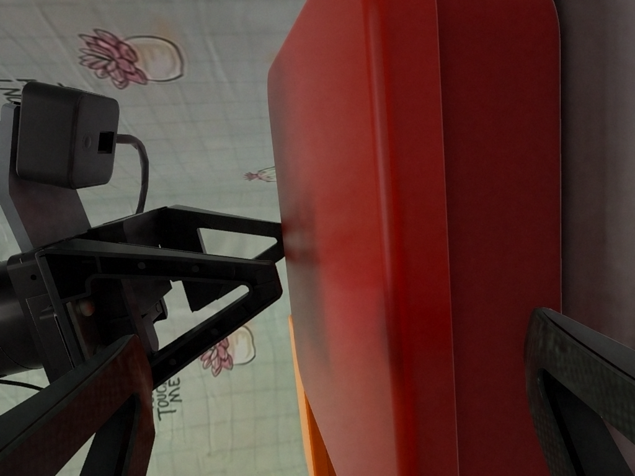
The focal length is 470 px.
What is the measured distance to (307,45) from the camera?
142mm

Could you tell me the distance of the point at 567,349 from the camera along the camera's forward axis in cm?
8.0

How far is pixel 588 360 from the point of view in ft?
0.244

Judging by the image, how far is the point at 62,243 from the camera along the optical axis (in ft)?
0.548

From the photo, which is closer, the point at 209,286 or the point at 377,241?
the point at 377,241

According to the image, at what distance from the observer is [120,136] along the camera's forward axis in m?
0.262

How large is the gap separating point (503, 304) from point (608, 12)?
77mm

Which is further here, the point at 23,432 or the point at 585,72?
the point at 585,72

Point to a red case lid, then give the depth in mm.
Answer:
(369, 218), 103 mm

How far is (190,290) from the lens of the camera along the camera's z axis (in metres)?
0.288

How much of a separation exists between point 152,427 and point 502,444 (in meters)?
0.103

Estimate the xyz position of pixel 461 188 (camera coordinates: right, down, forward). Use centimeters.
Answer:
(3.9, -1.3, 12.5)

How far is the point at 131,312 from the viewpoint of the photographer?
176 millimetres

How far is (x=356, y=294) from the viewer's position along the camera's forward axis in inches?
4.84

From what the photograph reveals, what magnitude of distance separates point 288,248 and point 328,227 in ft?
0.354

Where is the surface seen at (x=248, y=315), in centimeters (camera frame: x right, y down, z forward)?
(-2.7, 3.0, 18.1)

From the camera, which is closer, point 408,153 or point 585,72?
point 408,153

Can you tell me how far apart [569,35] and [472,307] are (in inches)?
3.02
